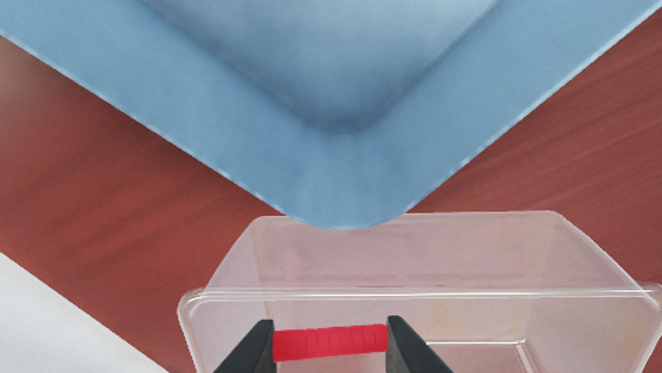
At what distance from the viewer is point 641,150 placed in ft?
0.569

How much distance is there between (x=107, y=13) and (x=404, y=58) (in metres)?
0.083

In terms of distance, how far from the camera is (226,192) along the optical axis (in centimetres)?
18.9

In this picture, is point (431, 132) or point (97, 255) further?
point (97, 255)

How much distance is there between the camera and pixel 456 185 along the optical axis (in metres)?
0.185

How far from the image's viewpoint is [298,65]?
0.155 meters

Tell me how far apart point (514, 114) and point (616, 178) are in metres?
0.083

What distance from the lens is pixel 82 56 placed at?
0.401 ft

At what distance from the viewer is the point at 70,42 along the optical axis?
0.400 feet

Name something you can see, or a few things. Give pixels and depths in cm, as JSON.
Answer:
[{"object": "red wall anchor", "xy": [321, 345], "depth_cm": 10.8}]

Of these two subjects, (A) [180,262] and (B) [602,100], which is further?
(A) [180,262]

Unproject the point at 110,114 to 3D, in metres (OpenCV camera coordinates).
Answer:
(-0.073, -0.024, 0.170)

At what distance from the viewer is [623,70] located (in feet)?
0.513

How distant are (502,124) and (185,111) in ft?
0.263

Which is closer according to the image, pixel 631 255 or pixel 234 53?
pixel 234 53

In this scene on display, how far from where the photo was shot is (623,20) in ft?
0.356

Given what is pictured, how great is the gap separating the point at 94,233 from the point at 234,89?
96mm

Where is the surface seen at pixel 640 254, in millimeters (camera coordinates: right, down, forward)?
(121, 27, 203)
